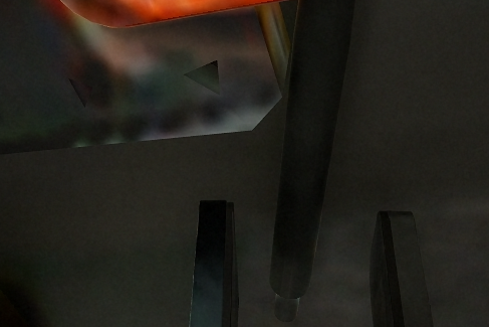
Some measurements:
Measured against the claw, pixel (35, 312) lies left.
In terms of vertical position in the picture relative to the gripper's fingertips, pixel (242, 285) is further down.
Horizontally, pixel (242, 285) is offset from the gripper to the left.
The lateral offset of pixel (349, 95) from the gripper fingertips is 8 millimetres to the right.
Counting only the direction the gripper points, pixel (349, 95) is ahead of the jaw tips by 13 millimetres.
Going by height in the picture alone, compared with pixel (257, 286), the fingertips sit higher.
